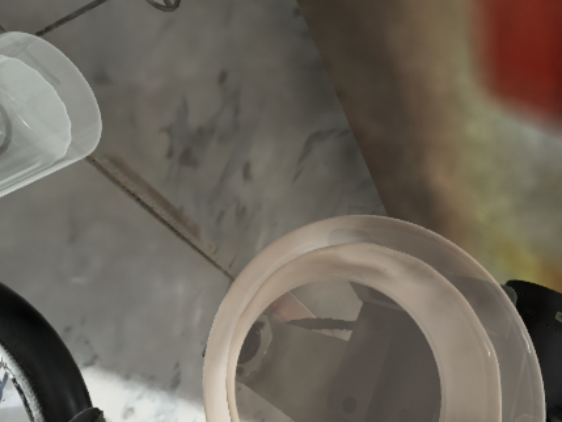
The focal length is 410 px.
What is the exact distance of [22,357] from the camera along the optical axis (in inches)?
6.01

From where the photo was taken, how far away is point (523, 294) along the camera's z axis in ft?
0.76

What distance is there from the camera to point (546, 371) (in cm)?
20.9

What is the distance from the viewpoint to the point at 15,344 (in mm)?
154

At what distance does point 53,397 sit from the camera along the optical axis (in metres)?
0.15

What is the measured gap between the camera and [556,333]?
0.21 metres

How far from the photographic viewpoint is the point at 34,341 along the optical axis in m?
0.16

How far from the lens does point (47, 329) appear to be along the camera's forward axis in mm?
162

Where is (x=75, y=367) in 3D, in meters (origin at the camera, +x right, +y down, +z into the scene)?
(-0.079, 0.061, 0.162)

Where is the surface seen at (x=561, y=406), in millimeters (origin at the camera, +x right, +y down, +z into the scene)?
(143, 100, 208)

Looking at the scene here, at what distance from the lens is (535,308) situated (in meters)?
0.22

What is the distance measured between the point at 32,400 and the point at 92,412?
0.08 m

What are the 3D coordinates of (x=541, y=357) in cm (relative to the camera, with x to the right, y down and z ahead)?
(13.6, 7.6, 21.2)

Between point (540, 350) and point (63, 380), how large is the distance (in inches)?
8.82

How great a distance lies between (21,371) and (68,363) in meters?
0.01
